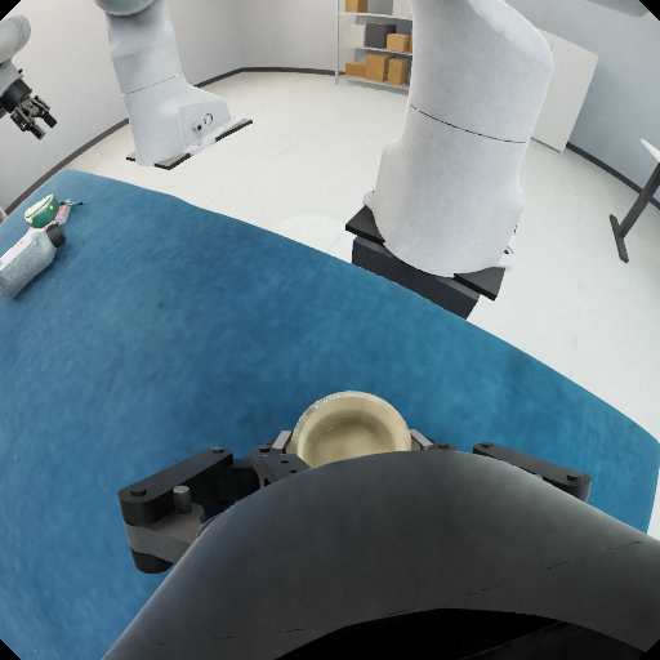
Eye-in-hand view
Q: Say the depth of the grey bottle at (21, 270).
A: 264 mm.
Q: camera to pixel (13, 304) distance pls
A: 275 mm.
Q: From this vantage point, how far off is pixel (451, 186)?
A: 217 mm.
Q: What is the direct line distance between the grey bottle at (21, 270) and pixel (451, 186)?
A: 512 mm.
